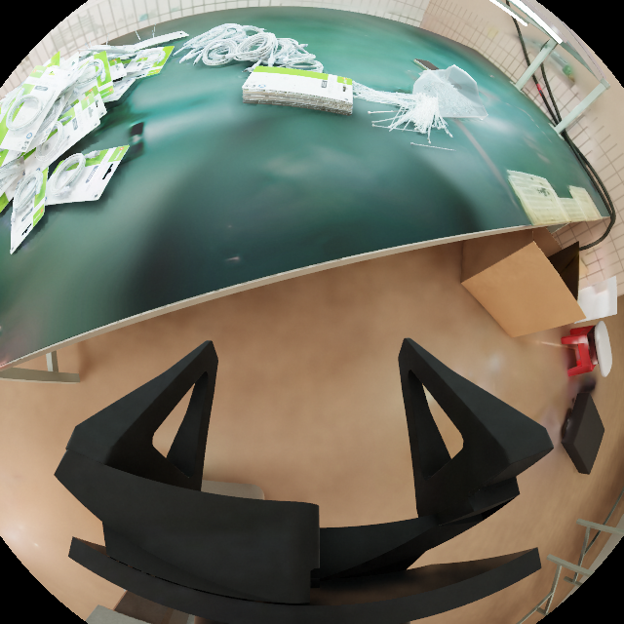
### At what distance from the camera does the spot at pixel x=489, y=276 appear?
The camera is 39.1 inches from the spot at pixel x=489, y=276.

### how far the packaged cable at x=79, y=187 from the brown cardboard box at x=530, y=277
Somewhere around 53.3 inches.

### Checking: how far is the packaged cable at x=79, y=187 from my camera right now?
9.5 inches from the camera.

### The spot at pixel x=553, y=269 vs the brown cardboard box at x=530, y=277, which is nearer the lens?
The spot at pixel x=553, y=269, it seems.

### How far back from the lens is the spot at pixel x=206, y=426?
That's 4.2 inches.

